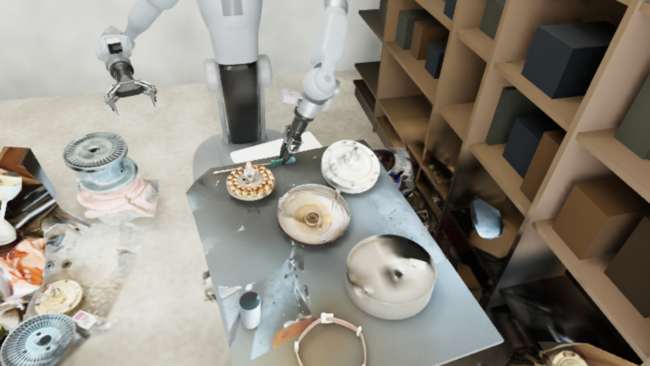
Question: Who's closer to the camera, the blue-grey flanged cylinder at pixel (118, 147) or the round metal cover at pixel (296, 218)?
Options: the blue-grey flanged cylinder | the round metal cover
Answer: the round metal cover

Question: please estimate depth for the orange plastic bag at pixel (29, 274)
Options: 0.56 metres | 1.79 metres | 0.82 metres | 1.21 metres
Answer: 1.79 metres

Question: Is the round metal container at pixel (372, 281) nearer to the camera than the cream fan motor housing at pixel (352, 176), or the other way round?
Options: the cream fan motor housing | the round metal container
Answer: the round metal container

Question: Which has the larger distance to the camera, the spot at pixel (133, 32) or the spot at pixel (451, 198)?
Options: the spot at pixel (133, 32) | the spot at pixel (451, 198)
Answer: the spot at pixel (451, 198)

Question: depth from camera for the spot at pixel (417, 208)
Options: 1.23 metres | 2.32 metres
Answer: 2.32 metres

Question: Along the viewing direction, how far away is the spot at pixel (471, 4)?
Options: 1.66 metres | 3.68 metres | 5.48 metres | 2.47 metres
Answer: 1.66 metres

